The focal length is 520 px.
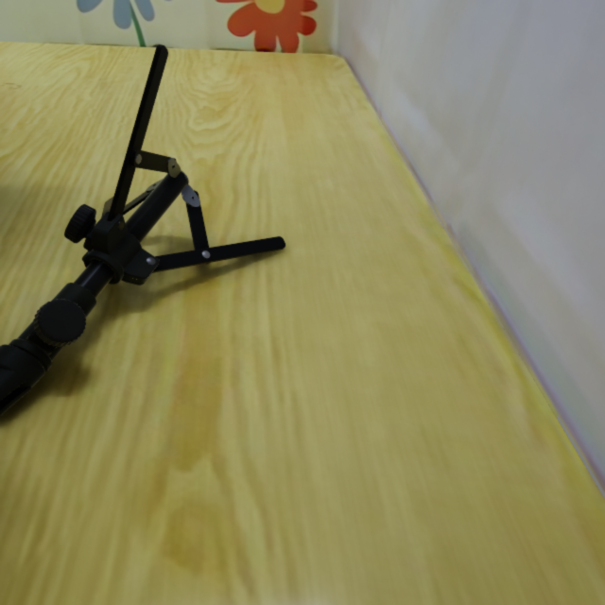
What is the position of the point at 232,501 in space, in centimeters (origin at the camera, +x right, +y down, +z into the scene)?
(-3.0, 8.5, 22.2)

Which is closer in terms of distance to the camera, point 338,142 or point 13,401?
point 13,401

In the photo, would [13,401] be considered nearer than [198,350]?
Yes

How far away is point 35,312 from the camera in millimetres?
307

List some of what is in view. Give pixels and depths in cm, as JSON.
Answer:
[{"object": "black tabletop tripod", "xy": [123, 257], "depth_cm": 29.7}]

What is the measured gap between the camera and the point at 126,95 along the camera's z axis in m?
0.60

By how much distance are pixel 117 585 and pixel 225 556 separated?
40 millimetres

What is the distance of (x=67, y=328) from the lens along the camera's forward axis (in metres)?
0.25

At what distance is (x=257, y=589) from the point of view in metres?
0.20

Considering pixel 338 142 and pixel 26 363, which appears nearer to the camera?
pixel 26 363

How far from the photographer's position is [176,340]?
0.30m

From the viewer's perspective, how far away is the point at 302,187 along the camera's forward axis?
451 mm

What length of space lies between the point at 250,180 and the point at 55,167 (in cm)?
16.8

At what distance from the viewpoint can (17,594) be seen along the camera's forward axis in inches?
7.45

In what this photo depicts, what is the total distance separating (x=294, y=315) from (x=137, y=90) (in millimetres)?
440

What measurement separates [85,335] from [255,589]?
6.68 inches

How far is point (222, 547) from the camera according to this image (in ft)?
0.68

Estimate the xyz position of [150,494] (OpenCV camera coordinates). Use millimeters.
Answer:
(-65, 82, 222)
